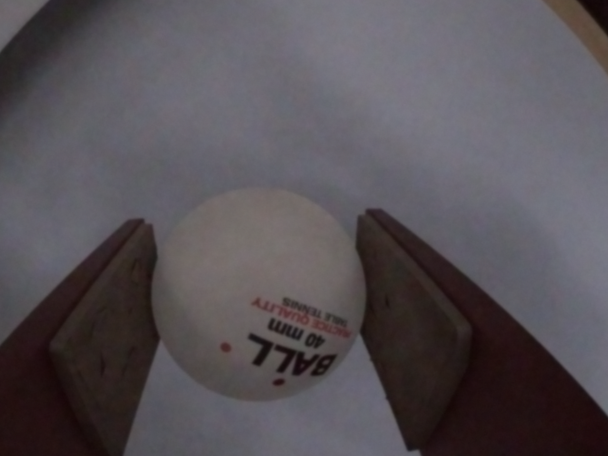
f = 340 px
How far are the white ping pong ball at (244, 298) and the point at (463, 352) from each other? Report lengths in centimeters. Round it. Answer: 3 centimeters
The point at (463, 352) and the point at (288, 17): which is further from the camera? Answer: the point at (288, 17)
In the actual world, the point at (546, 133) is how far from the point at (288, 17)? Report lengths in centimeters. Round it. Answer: 15 centimeters
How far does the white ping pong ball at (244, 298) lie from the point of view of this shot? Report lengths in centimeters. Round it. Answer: 4 centimeters
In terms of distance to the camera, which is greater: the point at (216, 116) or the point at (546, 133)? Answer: the point at (546, 133)
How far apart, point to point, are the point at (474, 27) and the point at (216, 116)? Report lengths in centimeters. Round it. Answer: 15 centimeters
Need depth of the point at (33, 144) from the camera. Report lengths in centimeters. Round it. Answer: 12 centimeters
